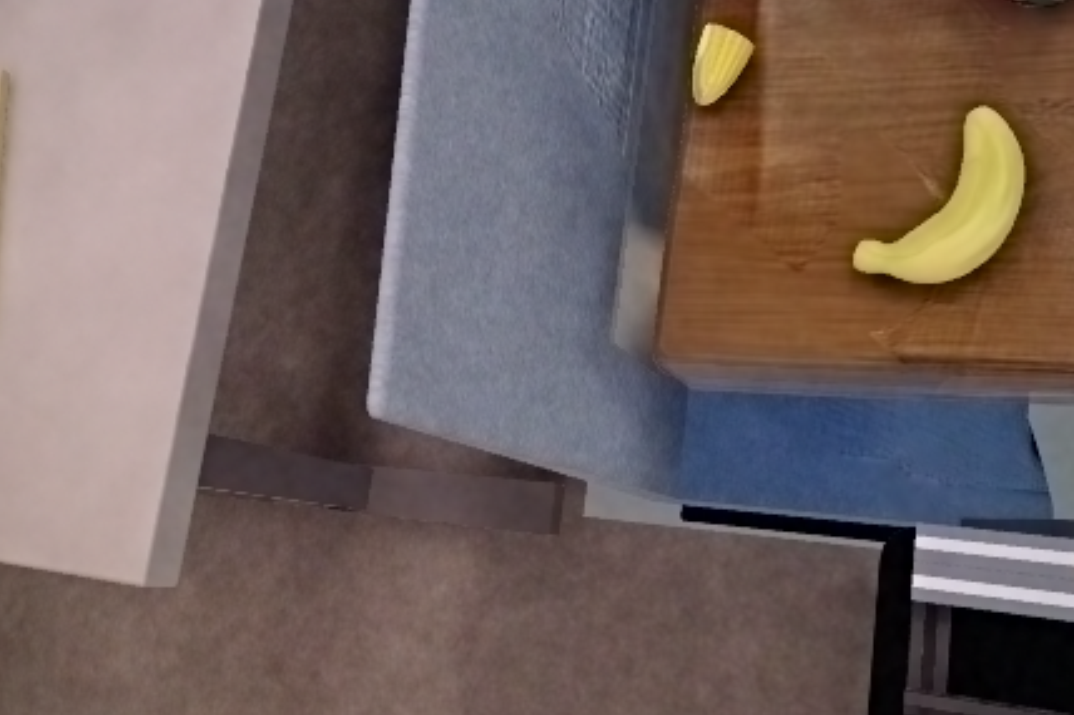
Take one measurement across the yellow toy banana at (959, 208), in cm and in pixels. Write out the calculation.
Physical size ≈ 8.6 cm
Edge pixels: (901, 278), (1016, 142)
Size in the image = √((1016 − 901)² + (278 − 142)²) = 178 px
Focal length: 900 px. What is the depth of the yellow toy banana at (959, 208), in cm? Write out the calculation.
Distance from the camera = focal length × physical size ÷ size in the image = 900 × 8.6 ÷ 178 = 43.5 cm
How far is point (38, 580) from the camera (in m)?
1.538
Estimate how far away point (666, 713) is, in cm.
113.1
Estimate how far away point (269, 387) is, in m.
1.450
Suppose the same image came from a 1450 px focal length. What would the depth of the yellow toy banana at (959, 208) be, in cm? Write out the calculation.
Distance from the camera = focal length × physical size ÷ size in the image = 1450 × 8.6 ÷ 178 = 70.1 cm
